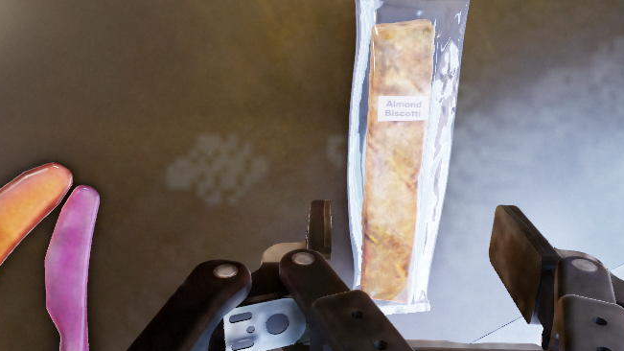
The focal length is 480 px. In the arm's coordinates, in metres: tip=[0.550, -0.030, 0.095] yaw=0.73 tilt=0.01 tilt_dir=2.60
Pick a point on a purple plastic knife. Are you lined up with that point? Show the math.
Purple plastic knife: at (83, 200)
Where the gripper would land: (397, 183)
Gap right in the picture ≈ -0.144 m
Gap up in the picture ≈ -0.020 m
Picture right, in the arm's axes = (cos(yaw), sin(yaw)) = (cos(0.73), sin(0.73)) = (0.745, 0.667)
Picture up, in the arm's axes = (-sin(yaw), cos(yaw)) = (-0.667, 0.745)
Move = gap right × picture right + gap up × picture up = -0.144 × (0.745, 0.667) + (-0.020) × (-0.667, 0.745) = (-0.094, -0.111) m
Target = tip + move = (0.550, -0.030) + (-0.094, -0.111) = (0.456, -0.141) m
Length of the move = √((-0.094)² + (-0.111)²) = 0.145 m
Lined up (within 0.02 m)? 0.145 ≥ 0.02, so no
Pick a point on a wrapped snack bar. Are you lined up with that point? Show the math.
Wrapped snack bar: at (399, 11)
Where the gripper would land: (397, 183)
Gap right in the picture ≈ -0.004 m
Gap up in the picture ≈ 0.069 m
Picture right, in the arm's axes = (cos(yaw), sin(yaw)) = (cos(0.73), sin(0.73)) = (0.745, 0.667)
Picture up, in the arm's axes = (-sin(yaw), cos(yaw)) = (-0.667, 0.745)
Move = gap right × picture right + gap up × picture up = -0.004 × (0.745, 0.667) + 0.069 × (-0.667, 0.745) = (-0.049, 0.049) m
Target = tip + move = (0.550, -0.030) + (-0.049, 0.049) = (0.501, 0.019) m
Length of the move = √((-0.049)² + 0.049²) = 0.069 m
Lined up (within 0.02 m)? 0.069 ≥ 0.02, so no
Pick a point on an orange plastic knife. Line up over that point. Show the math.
Orange plastic knife: at (13, 222)
Where the gripper would land: (397, 183)
Gap right in the picture ≈ -0.178 m
Gap up in the picture ≈ -0.033 m
Picture right, in the arm's axes = (cos(yaw), sin(yaw)) = (cos(0.73), sin(0.73)) = (0.745, 0.667)
Picture up, in the arm's axes = (-sin(yaw), cos(yaw)) = (-0.667, 0.745)
Move = gap right × picture right + gap up × picture up = -0.178 × (0.745, 0.667) + (-0.033) × (-0.667, 0.745) = (-0.111, -0.143) m
Target = tip + move = (0.550, -0.030) + (-0.111, -0.143) = (0.439, -0.173) m
Length of the move = √((-0.111)² + (-0.143)²) = 0.181 m
Lined up before moving (within 0.02 m)? 0.181 ≥ 0.02, so no
